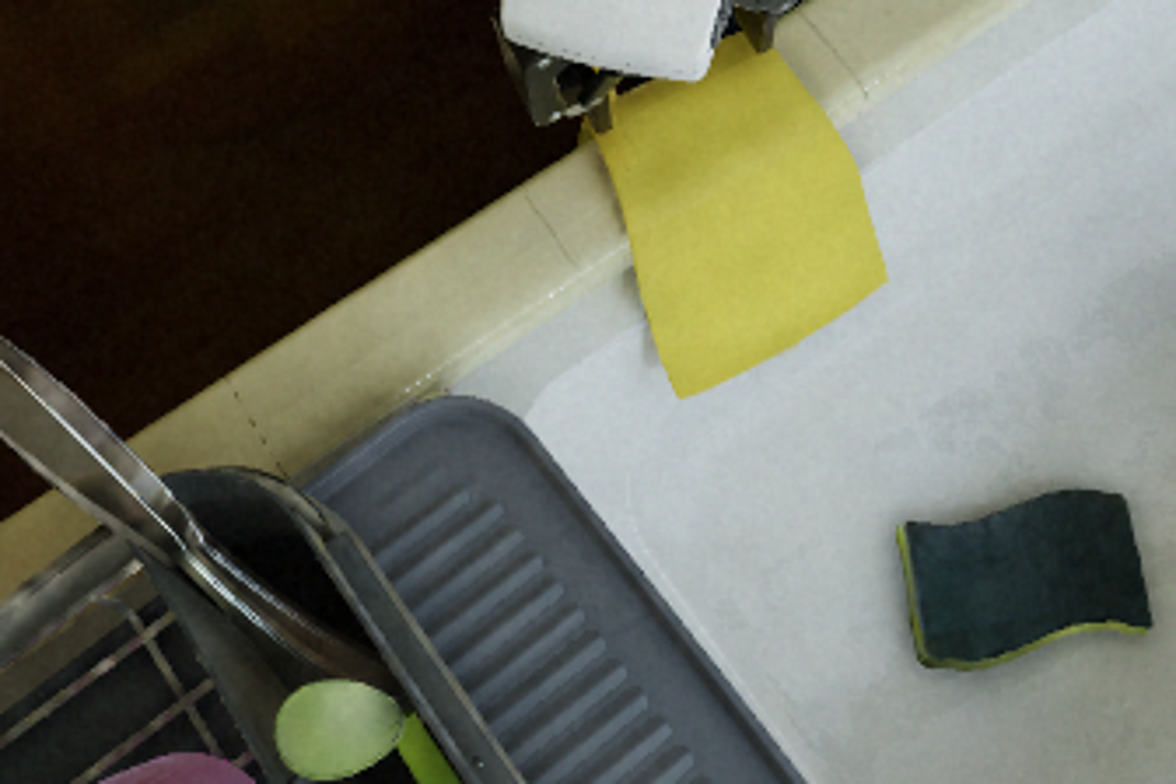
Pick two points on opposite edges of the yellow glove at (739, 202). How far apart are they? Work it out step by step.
Actual size: about 11.2 cm
Opposite edges: (633, 253), (850, 151)
Apparent size = sqrt((850 - 633)^2 + (253 - 151)^2) = 240 px
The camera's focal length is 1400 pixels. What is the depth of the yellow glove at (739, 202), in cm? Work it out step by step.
Distance from the camera = focal length * actual size / apparent size = 1400 * 11.2 / 240 = 65.3 cm
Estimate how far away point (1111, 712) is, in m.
0.705
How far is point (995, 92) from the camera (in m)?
0.679
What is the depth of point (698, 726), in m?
0.521
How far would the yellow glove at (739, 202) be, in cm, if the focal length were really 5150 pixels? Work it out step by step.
Distance from the camera = focal length * actual size / apparent size = 5150 * 11.2 / 240 = 240.3 cm
